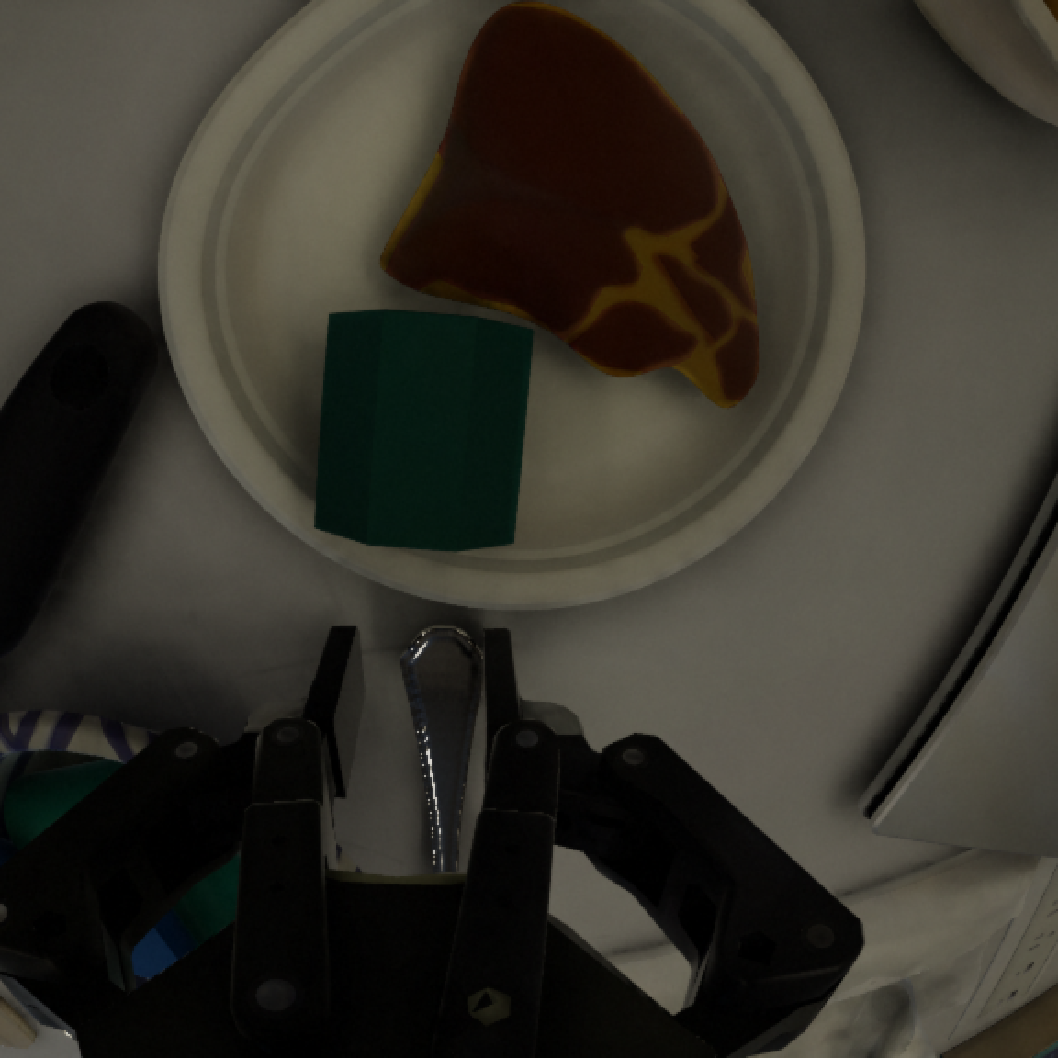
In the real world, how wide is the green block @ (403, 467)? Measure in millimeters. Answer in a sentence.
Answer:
The green block @ (403, 467) has a width of 37mm.
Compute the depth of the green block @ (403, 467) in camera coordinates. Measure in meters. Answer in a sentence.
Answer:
The camera is separated from the green block @ (403, 467) by 0.118m.
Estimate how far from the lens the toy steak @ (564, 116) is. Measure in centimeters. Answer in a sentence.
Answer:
In camera coordinates, the toy steak @ (564, 116) has a depth of 11.9cm.
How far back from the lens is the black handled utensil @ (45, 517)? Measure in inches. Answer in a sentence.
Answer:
Seen from the camera, the black handled utensil @ (45, 517) lies at a depth of 5.7in.
